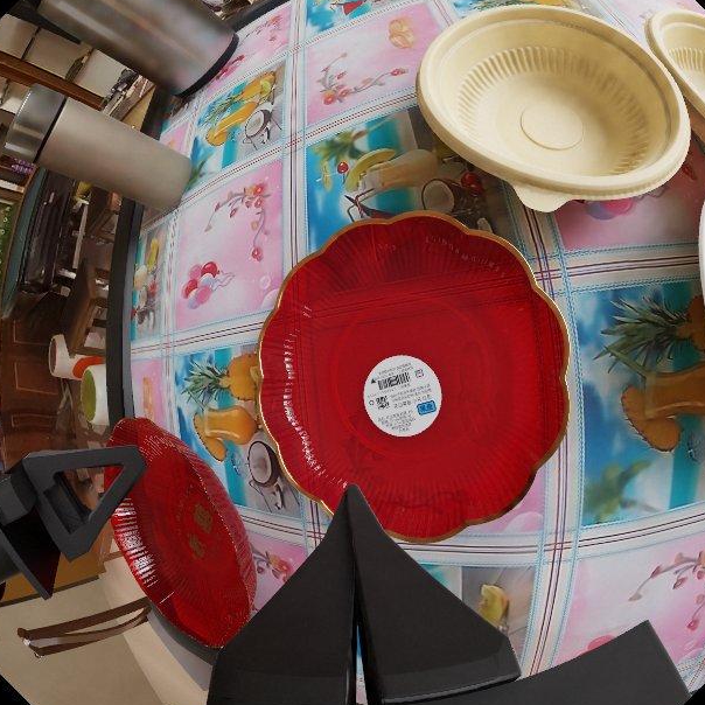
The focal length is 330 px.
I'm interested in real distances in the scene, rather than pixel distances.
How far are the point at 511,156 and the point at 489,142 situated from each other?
16 millimetres

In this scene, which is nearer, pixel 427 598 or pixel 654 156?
pixel 427 598

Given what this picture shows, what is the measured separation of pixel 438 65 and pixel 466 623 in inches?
8.96

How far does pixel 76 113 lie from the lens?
6.11 inches

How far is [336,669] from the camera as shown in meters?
0.031

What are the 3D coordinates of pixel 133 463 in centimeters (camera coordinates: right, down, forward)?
(-14.0, 7.2, 17.3)

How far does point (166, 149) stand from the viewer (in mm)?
252

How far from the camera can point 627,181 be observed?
0.091 m

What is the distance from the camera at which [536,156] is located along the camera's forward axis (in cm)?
14.9

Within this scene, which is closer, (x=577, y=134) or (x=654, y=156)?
(x=654, y=156)

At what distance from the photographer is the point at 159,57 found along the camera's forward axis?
235 millimetres

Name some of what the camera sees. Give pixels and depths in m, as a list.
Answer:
- red plate [435, 414]: 0.170 m
- thermos bottle [152, 183]: 0.253 m
- silver thermos jug [179, 33]: 0.218 m
- cream bowl [515, 113]: 0.153 m

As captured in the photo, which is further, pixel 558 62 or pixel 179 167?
pixel 179 167

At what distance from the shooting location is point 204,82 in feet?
0.978

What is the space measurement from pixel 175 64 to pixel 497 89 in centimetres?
36.8

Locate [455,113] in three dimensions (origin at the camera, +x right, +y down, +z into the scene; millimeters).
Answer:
(58, -135, 149)

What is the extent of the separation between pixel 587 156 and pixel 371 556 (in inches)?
8.51

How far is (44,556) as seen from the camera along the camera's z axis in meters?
0.111
